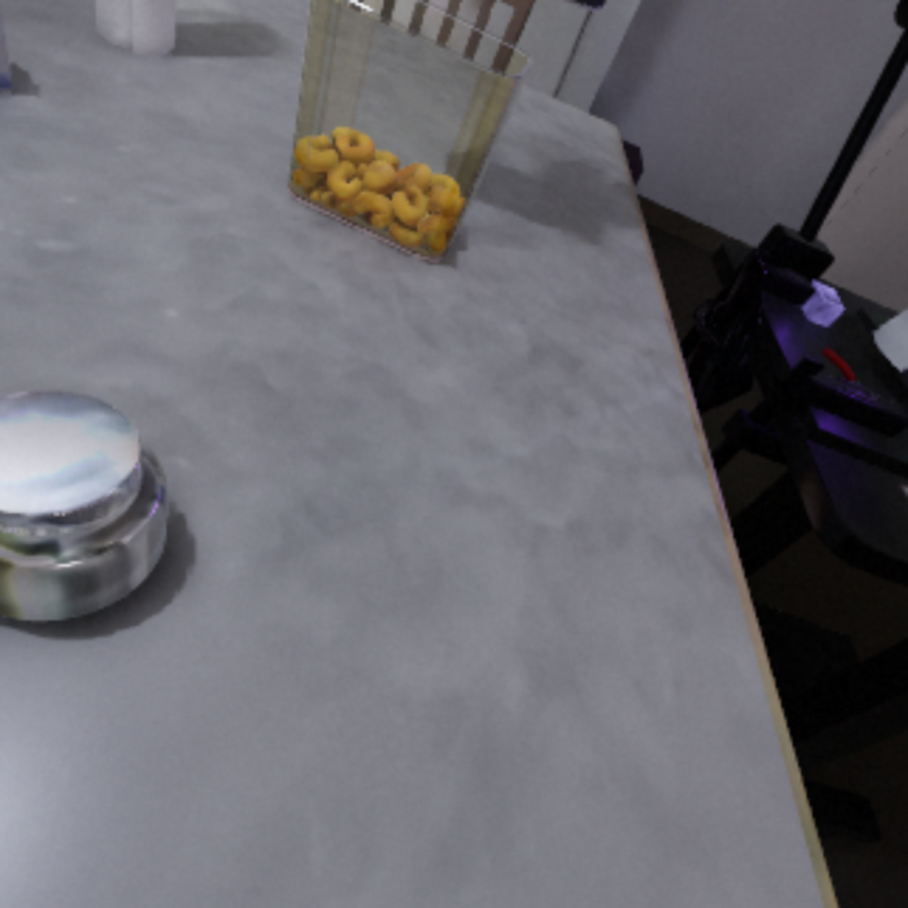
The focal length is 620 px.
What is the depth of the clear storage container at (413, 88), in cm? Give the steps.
Actual size ≈ 15.0 cm
Edges: (302, 75), (490, 158)
Apparent size = sqrt((490 - 302)^2 + (158 - 75)^2) = 206 px
Distance from the camera = focal length * actual size / apparent size = 620 * 15.0 / 206 = 45.1 cm
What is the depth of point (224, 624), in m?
0.265
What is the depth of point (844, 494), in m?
0.533
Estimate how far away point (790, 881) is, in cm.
27.6
